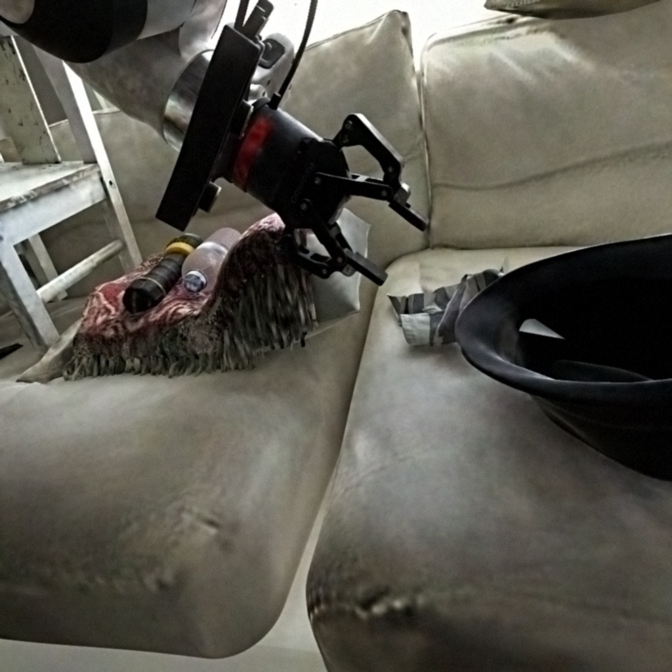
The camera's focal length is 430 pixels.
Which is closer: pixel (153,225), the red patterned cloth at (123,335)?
red patterned cloth at (123,335)
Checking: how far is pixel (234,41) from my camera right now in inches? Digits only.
10.1
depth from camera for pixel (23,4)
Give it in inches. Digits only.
9.3
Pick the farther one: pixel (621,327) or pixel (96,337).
pixel (96,337)
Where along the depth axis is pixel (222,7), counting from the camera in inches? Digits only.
13.7
